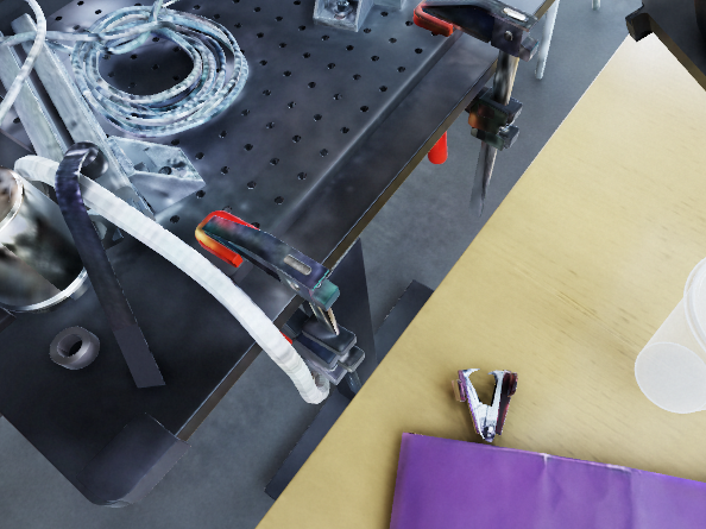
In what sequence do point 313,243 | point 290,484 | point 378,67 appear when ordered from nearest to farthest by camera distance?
point 313,243, point 290,484, point 378,67

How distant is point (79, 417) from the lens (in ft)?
0.95

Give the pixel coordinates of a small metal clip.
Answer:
(491, 424)

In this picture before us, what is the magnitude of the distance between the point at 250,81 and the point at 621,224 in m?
0.36

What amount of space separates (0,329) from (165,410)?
0.13 metres

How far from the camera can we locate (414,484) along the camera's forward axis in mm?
348

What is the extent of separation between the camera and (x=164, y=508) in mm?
1048

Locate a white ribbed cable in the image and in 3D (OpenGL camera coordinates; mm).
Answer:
[309,386], at (-32, -91, -361)

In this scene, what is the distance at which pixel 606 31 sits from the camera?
1.69 meters

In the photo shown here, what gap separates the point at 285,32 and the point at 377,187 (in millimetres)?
177

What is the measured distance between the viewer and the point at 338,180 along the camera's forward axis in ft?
1.19

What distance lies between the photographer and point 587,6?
176.4cm

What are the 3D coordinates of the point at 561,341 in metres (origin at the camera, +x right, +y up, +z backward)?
(0.177, -0.066, -0.403)

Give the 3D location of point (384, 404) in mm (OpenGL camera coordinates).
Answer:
(26, -114, -390)

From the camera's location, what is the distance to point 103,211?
0.29 m

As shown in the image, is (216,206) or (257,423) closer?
(216,206)

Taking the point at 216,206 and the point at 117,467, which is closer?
the point at 117,467

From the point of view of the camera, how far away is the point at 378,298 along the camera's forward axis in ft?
4.12

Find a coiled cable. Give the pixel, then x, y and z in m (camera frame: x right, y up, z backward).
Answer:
[117,20], at (-0.193, 0.200, -0.426)

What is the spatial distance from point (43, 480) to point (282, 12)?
1.15 metres
